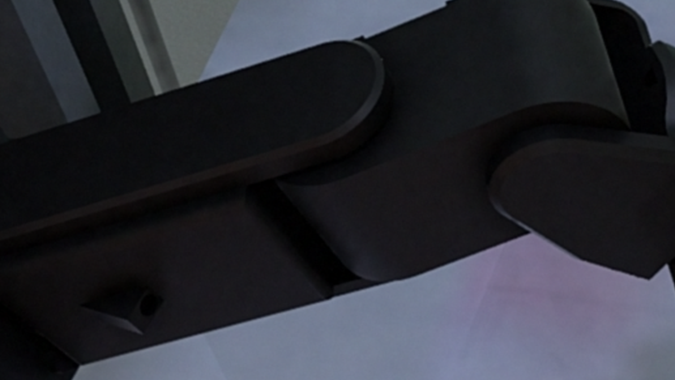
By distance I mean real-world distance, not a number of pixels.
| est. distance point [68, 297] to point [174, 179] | 0.065 m |
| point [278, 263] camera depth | 0.454 m |
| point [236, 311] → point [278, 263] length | 0.032 m |
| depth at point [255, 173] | 0.429 m |
